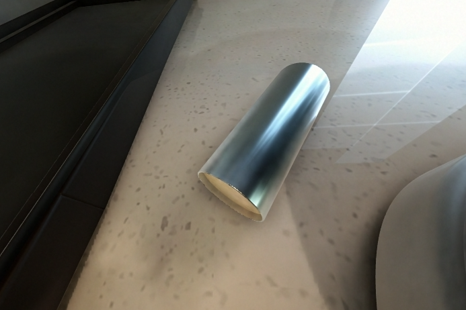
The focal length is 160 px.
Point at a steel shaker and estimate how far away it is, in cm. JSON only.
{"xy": [231, 171], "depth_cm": 5.4}
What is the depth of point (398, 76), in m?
0.117
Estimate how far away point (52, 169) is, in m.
0.068
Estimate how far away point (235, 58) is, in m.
0.158
